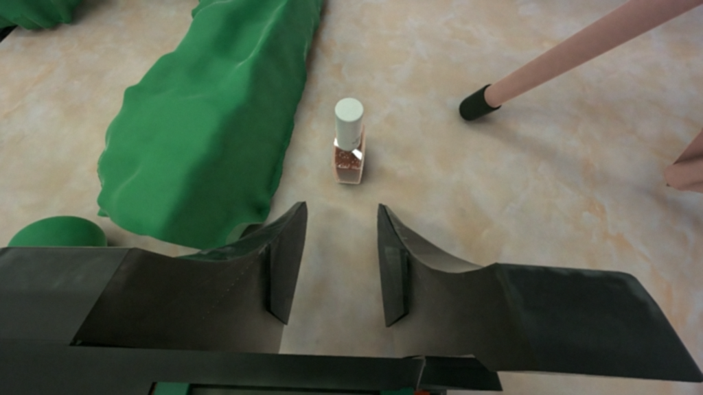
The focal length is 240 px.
Distance from camera to the surface at (x=7, y=120) minus distance to the small bottle located at (x=347, y=166): what is it? Roughly is fine.
Answer: About 5 cm
Quick one: depth of the white nail polish cap located at (x=345, y=126)? Roughly is fine.
Answer: About 13 cm
how far away is the pink music stand located at (x=566, y=58) from the camera in this shot
Roughly is fine.
Answer: About 12 cm
Is the green cloth located at (x=158, y=184) more in the foreground than the surface at (x=385, y=35)? (yes/no)
Answer: Yes
Under 8.6 cm from the camera, the surface at (x=187, y=169)? (yes/no)
Answer: No
Give me the depth of the surface at (x=693, y=96). Roughly is fine.
Answer: About 21 cm
Is the surface at (x=561, y=212) out past 10 cm from the camera? (yes/no)
Answer: Yes
